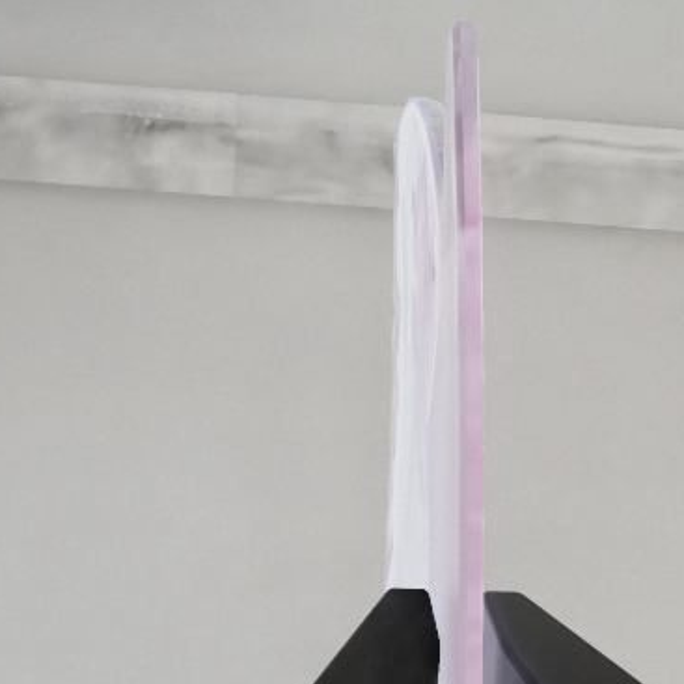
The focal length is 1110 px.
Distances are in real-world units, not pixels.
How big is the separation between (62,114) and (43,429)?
88 millimetres

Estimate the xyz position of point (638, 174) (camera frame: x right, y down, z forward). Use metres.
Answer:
(0.087, -0.049, 0.326)

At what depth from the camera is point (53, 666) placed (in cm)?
29.3

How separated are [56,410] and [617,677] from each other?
24.2 cm

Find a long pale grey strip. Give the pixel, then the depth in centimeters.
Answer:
(588, 170), 32.4 centimeters

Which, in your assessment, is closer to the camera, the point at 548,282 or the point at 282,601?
the point at 282,601

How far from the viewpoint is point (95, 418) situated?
0.307 m

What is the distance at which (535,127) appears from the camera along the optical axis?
0.316 meters

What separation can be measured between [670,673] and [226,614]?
12.5 centimetres

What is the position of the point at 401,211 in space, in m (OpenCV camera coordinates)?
(0.011, -0.024, 0.205)

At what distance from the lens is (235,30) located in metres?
0.272

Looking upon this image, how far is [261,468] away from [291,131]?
96 mm

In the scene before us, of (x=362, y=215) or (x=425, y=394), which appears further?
(x=362, y=215)

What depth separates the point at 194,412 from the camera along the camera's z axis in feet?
1.013

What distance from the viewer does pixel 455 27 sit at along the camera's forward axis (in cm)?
9.0

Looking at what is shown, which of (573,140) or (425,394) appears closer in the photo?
(425,394)

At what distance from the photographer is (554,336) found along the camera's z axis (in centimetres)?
32.0

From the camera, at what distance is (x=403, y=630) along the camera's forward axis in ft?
0.312
